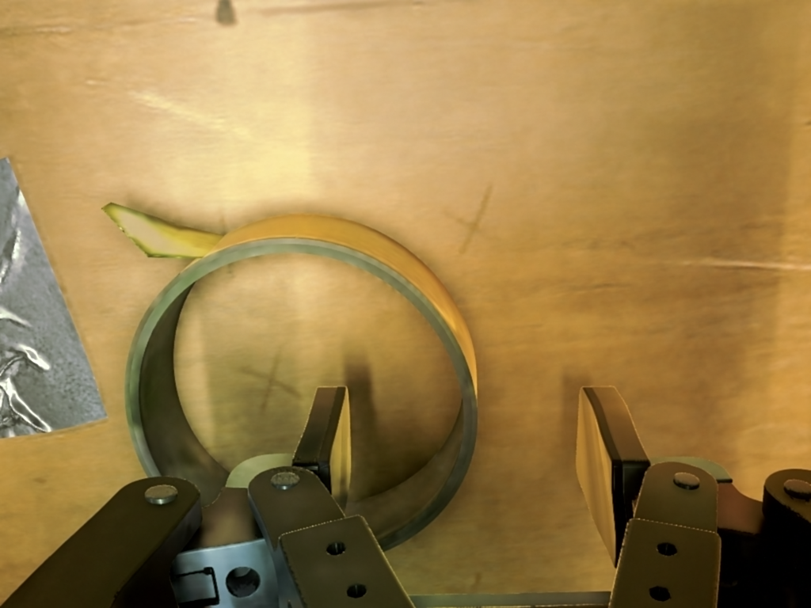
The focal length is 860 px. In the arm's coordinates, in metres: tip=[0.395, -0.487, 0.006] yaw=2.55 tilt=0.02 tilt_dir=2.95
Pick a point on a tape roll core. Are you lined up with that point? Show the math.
Tape roll core: pixel (376, 252)
Going straight down, the gripper lands at: (453, 362)
Offset right in the picture ~ -0.020 m
Offset up in the picture ~ 0.035 m
Picture right, in the arm's axes = (cos(yaw), sin(yaw)) = (cos(2.55), sin(2.55)) = (-0.830, 0.558)
Picture up, in the arm's axes = (-sin(yaw), cos(yaw)) = (-0.558, -0.830)
Move = offset right * picture right + offset up * picture up = -0.020 * (-0.830, 0.558) + 0.035 * (-0.558, -0.830) = (-0.003, -0.040) m
Target = tip + move = (0.395, -0.487) + (-0.003, -0.040) = (0.392, -0.527) m
Distance to move = sqrt((-0.003)**2 + (-0.040)**2) = 0.040 m
Lined up (within 0.02 m)? 0.040 >= 0.02, so no
